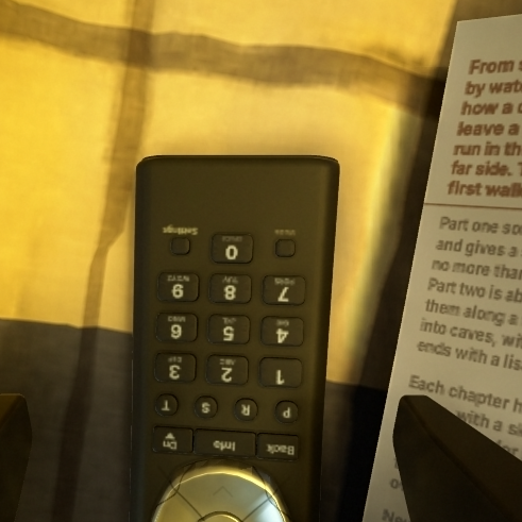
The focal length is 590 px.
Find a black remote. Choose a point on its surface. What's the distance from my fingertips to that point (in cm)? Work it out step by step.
Where the fingertips would meet: pixel (212, 420), depth ≈ 10.1 cm
Black remote: pixel (223, 232), depth ≈ 14.0 cm
Forward = object depth - fingertip depth = 14.0 - 10.1 = 3.9 cm
Right of the fingertips ≈ 0.3 cm
Down from the fingertips ≈ -3.9 cm
Distance = sqrt(forward^2 + right^2 + down^2) = sqrt(3.9^2 + 0.3^2 + (-3.9)^2) = 5.5 cm
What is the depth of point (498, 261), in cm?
11.8
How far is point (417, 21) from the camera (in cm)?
14.1
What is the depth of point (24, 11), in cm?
14.5
